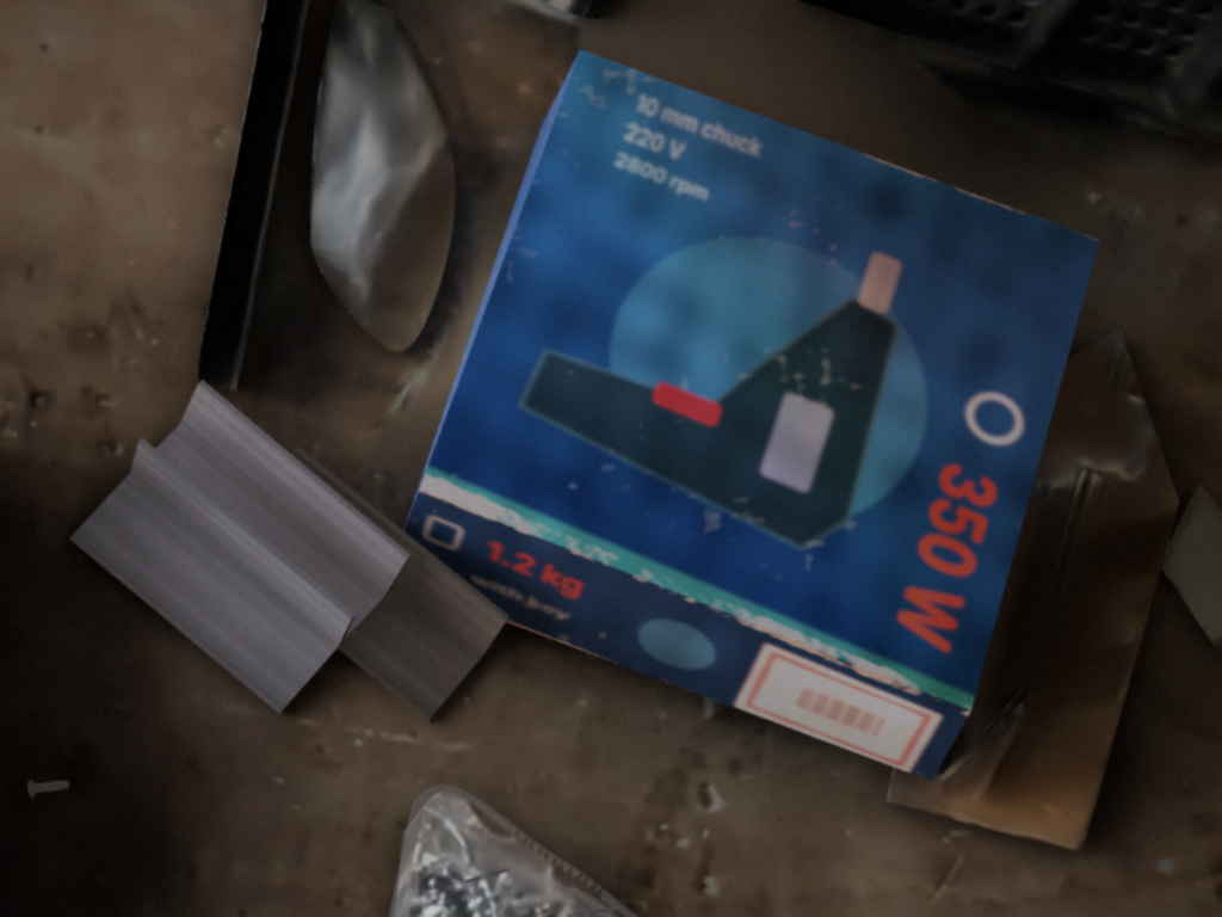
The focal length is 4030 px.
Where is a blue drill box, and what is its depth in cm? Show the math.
Pixel: (813, 397)
Edges: (477, 312), (1024, 513)
Size in the image = √((1024 − 477)² + (513 − 312)²) = 583 px
True size ≈ 20.3 cm
Depth = focal length × true size / size in the image = 4030 × 20.3 / 583 = 140.3 cm
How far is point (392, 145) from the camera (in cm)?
144.6
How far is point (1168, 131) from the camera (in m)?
1.58
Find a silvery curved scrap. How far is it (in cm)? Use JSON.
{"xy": [353, 244], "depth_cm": 143.1}
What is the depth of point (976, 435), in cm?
141.1
